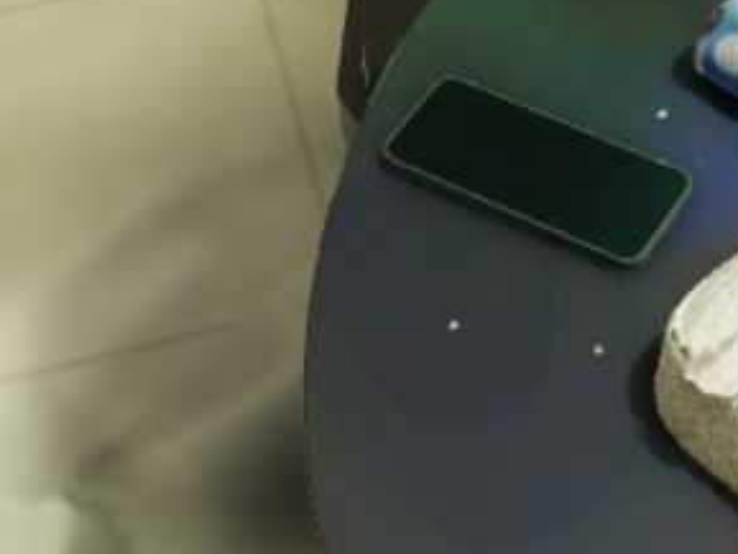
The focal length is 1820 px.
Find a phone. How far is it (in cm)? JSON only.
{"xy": [494, 164], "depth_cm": 108.7}
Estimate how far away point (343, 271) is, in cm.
106.2
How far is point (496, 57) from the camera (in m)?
1.153
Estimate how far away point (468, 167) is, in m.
1.087
